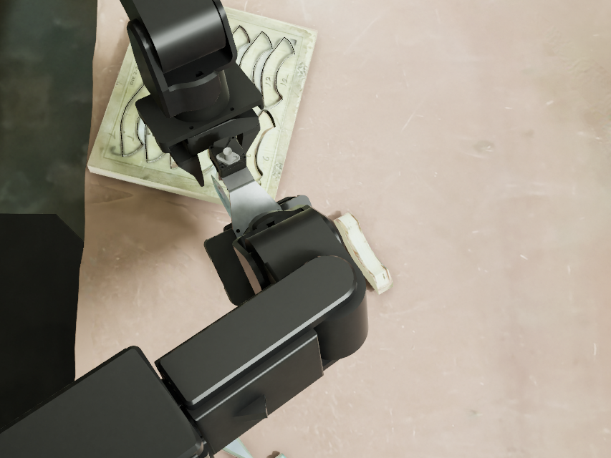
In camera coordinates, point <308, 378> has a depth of 22.2 in.
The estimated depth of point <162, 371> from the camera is 20.3 in.
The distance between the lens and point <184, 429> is 18.6 in.
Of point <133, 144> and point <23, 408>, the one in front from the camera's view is point <133, 144>.
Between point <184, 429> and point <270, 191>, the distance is 16.9 in.
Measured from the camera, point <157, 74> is 24.6 in away.
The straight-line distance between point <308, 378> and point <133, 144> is 16.4 in.
